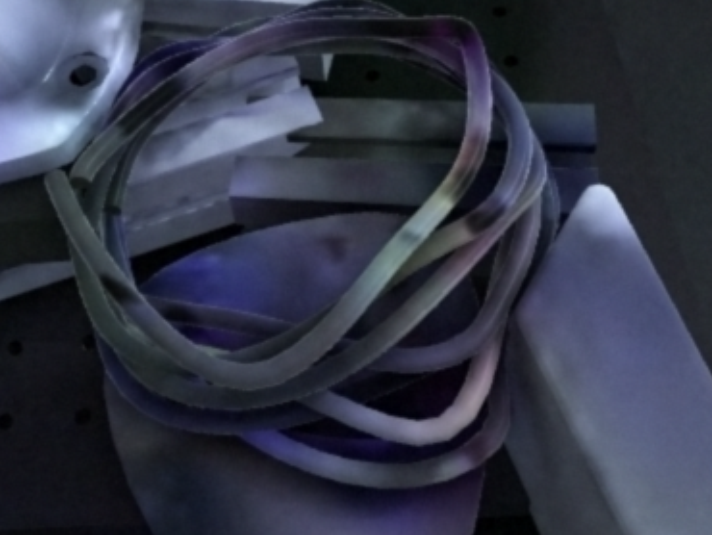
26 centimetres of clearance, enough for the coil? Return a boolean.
True
